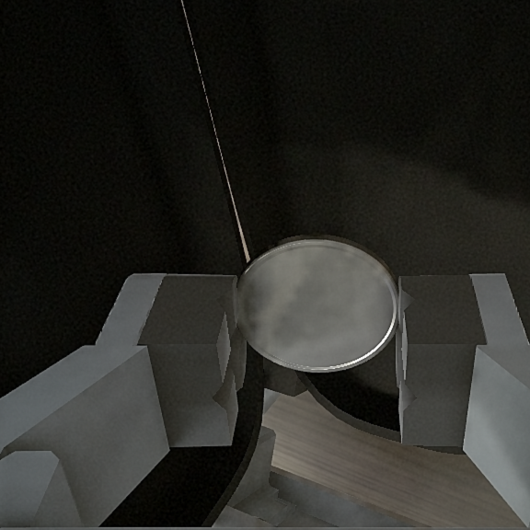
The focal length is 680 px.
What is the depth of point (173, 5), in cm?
9.6
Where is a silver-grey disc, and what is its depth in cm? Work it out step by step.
Position in the image: (340, 286)
Edge pixels: (238, 303), (398, 303)
Span in pixels = 398 − 238 = 160 px
Physical span ≈ 2.3 cm
Distance from the camera = focal length × physical span / span in pixels = 680 × 2.3 / 160 = 9.8 cm
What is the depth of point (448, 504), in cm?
21.5
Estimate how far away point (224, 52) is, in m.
0.107
